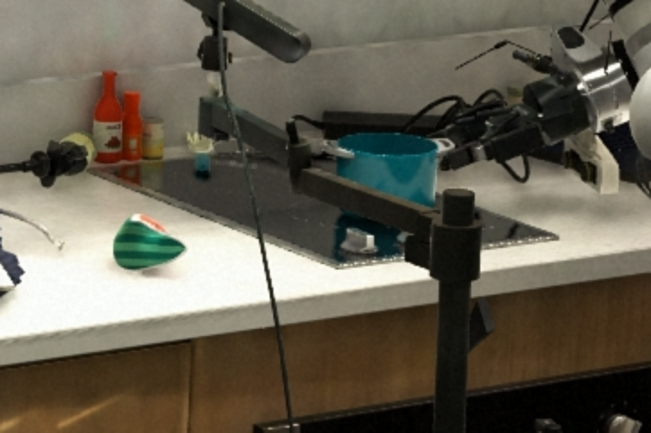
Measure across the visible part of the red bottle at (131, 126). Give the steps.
Physical size ≈ 8.3 cm
Opposite edges: (131, 91), (131, 161)
Size in pixels = 161 − 91 = 70 px
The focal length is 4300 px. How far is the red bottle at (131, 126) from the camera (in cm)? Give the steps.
Depth = focal length × physical size / size in pixels = 4300 × 8.3 / 70 = 509.9 cm
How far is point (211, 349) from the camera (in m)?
4.437
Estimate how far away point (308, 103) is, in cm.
519.8
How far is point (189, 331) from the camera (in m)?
4.394
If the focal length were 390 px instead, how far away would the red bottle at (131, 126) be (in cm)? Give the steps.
Depth = focal length × physical size / size in pixels = 390 × 8.3 / 70 = 46.2 cm
